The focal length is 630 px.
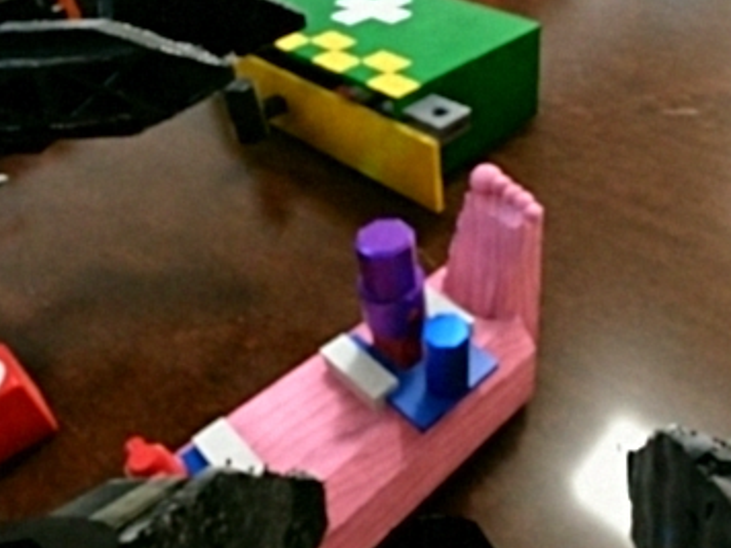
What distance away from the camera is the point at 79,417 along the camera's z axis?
251 mm

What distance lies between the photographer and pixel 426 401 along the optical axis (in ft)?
0.574

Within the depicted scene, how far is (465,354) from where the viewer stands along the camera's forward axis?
163 mm

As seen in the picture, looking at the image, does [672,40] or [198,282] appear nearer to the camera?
[198,282]

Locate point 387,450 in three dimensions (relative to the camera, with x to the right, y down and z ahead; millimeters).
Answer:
(10, 46, 175)

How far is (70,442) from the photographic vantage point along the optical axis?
0.244 meters

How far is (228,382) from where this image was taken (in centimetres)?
25.0

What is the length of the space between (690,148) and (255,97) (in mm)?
234

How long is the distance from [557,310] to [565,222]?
0.058 meters

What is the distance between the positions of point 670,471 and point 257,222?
27.2cm

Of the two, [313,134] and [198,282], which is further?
[313,134]

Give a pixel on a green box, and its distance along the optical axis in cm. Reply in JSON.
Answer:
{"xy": [378, 48], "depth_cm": 31.8}

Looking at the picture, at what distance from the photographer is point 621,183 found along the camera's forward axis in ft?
0.980

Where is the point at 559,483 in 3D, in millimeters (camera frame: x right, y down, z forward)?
(65, 65, 195)

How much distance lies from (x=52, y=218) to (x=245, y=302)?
123 mm

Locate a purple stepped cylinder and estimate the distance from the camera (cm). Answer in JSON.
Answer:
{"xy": [389, 294], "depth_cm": 16.7}

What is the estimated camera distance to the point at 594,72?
0.389 m

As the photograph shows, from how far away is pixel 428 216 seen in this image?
303 mm
